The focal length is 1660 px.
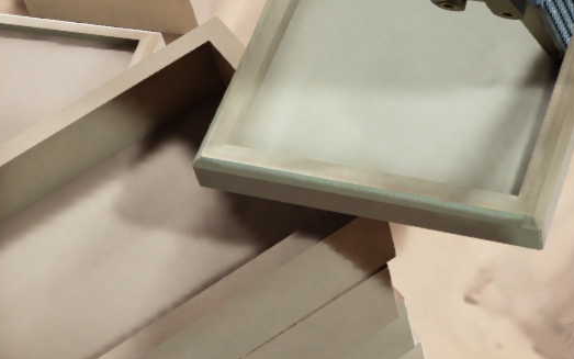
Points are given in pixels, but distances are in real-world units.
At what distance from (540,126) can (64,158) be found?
224 millimetres

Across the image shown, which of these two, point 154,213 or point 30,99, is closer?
point 154,213

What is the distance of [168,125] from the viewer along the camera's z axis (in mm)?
736

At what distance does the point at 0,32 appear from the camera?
3.528 ft

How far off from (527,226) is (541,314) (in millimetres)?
379

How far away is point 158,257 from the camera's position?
0.694 meters

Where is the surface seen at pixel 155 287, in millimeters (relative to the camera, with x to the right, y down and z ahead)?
(-54, 44, 685)

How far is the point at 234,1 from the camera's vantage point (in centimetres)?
112.0

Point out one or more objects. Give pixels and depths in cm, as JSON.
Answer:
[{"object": "tray", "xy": [372, 303], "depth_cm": 69.1}]

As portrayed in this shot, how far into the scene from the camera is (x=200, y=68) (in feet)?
2.382

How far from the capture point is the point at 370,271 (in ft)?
2.221

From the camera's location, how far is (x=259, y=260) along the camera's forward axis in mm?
643

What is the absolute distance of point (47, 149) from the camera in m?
0.706

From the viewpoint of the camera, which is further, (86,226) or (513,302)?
(513,302)

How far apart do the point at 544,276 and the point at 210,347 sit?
0.347 metres

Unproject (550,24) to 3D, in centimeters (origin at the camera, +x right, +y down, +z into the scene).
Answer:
(9.1, -5.3, 57.1)

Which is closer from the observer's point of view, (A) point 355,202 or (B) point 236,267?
(A) point 355,202

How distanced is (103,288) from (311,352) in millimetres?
90
